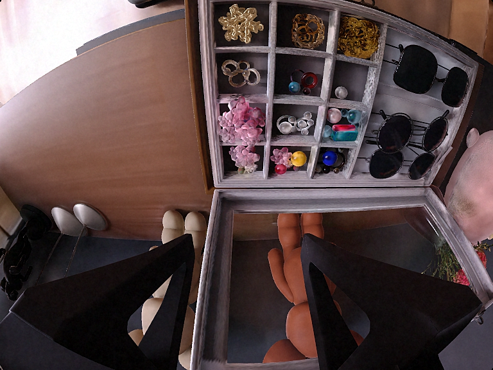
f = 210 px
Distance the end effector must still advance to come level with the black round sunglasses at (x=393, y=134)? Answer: about 0.113 m
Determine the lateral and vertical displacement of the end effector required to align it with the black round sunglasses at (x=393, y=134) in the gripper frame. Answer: right 0.159 m, up 0.046 m
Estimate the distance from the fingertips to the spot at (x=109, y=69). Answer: about 0.269 m
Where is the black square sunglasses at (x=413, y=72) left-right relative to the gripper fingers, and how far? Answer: right 0.162 m
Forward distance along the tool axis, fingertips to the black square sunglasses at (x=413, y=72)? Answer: about 0.090 m
